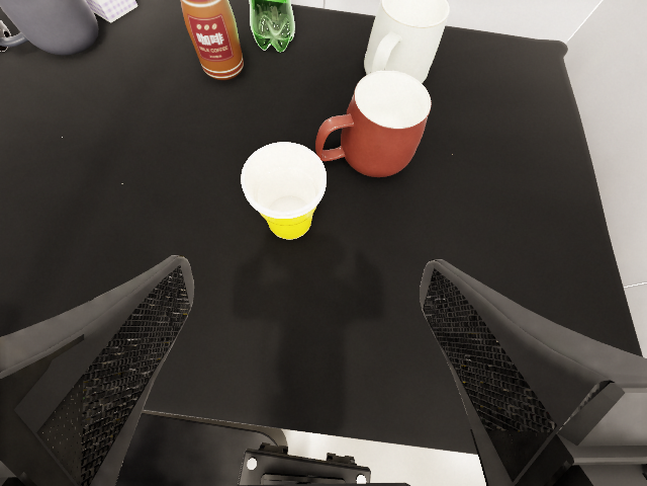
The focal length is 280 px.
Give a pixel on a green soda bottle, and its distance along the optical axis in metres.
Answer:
(273, 26), 0.386 metres

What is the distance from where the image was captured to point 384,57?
0.34m

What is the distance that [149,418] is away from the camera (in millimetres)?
721

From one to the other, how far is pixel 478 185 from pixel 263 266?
287mm

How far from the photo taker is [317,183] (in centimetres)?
27.3

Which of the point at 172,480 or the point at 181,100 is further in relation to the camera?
the point at 172,480

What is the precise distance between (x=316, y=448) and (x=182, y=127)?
95.8cm

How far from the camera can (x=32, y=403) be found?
5.1cm

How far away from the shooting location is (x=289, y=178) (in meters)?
0.30

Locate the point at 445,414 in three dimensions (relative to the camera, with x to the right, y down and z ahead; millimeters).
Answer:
(115, 162, 267)

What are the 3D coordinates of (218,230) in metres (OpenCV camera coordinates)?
(-0.119, -0.014, 0.320)

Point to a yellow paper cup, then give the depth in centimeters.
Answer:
(302, 219), 26.4 centimeters

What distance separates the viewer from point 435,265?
4.29 inches

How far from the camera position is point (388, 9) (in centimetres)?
37.6

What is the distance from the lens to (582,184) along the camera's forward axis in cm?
36.9

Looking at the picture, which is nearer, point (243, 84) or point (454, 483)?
point (243, 84)

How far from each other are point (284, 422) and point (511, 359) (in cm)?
24.6

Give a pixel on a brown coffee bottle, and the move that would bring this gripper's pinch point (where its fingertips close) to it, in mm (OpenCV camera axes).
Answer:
(219, 33), offset (-119, -263, 219)

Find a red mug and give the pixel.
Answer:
[399,115]

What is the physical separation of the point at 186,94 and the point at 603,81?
593mm
